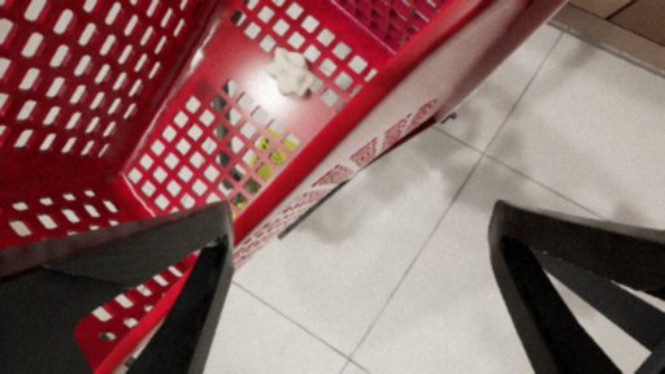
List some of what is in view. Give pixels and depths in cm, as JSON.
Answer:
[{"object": "red shopping cart", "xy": [205, 64], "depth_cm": 41.2}]

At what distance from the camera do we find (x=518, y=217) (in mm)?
83

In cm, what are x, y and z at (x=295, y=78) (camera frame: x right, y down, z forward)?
(-4.4, -12.8, 36.9)

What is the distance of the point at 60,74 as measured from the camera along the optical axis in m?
0.30

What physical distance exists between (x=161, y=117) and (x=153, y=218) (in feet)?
1.35

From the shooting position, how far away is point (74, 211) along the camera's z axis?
0.36 m

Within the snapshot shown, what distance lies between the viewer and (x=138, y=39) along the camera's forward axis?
1.124 feet

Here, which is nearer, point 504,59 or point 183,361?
point 183,361

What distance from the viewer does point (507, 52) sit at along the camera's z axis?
18.1 centimetres

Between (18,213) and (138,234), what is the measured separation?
382mm

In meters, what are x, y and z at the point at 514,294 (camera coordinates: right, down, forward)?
(0.048, 0.028, 0.083)

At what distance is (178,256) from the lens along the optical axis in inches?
2.58

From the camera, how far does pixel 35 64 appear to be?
10.80 inches

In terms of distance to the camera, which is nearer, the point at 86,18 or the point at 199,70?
the point at 86,18

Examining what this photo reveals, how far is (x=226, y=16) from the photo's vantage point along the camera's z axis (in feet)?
1.34

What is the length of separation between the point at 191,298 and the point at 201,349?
1.3 centimetres

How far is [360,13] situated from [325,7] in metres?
0.06

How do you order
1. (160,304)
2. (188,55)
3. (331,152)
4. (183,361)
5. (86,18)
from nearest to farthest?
(183,361) < (331,152) < (160,304) < (86,18) < (188,55)
